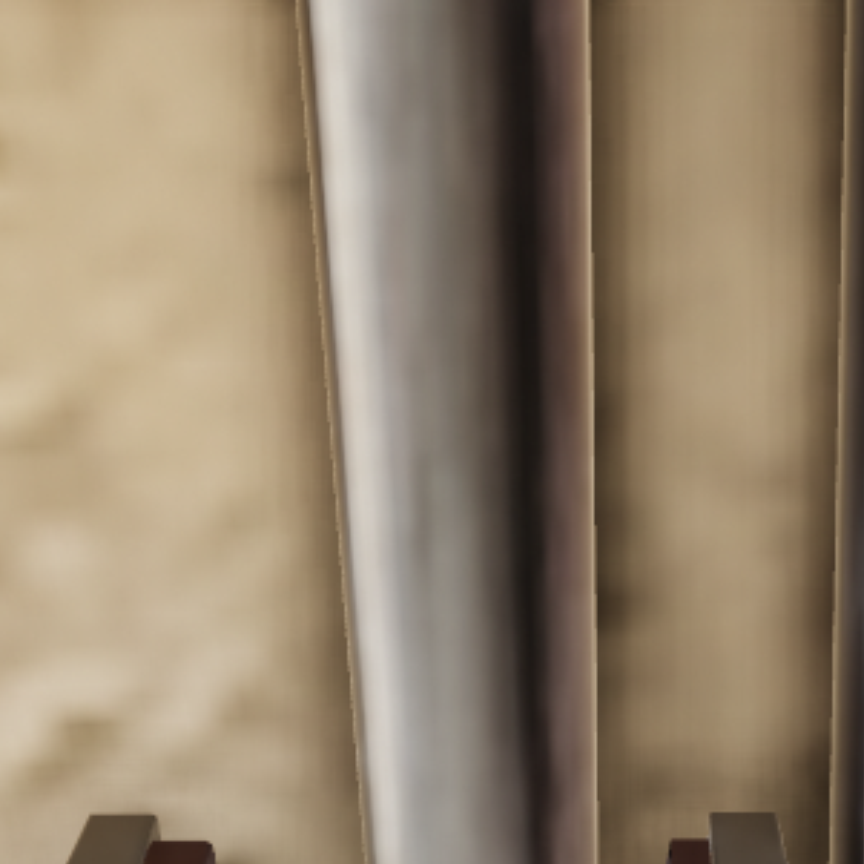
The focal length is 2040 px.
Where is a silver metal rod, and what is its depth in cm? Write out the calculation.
Position in the image: (489, 566)
Endpoints: (350, 692), (596, 683)
Size in pixels = √((596 − 350)² + (692 − 683)²) = 246 px
Physical size ≈ 1.2 cm
Depth = focal length × physical size ÷ size in pixels = 2040 × 1.2 ÷ 246 = 10.0 cm
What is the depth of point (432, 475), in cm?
9.1
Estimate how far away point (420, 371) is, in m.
0.088
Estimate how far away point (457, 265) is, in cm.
8.6
